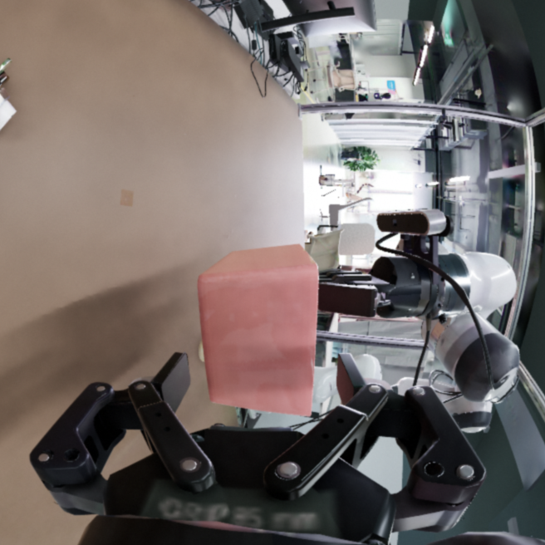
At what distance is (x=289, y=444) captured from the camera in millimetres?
77

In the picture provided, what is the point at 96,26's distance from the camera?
221 mm

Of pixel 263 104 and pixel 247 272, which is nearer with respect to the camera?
pixel 247 272

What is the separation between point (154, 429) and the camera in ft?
0.236

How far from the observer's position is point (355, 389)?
4.27 inches

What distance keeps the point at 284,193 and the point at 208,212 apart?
0.528 m

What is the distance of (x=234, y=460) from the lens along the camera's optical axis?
0.225 feet

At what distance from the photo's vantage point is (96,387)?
9.7 cm

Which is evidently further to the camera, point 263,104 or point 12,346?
point 263,104

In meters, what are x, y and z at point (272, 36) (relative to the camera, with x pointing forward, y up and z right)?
(0.762, 0.882, -0.006)

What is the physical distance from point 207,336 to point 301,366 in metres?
0.061

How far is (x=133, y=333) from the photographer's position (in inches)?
15.51

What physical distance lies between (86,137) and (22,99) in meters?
0.112

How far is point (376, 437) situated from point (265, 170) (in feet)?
2.792

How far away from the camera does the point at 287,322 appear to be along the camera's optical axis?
0.513ft

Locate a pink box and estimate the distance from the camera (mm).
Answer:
(266,306), 156 mm

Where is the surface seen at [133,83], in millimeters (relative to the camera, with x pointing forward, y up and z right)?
(323, 298, -223)

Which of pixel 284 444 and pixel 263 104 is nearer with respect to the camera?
pixel 284 444
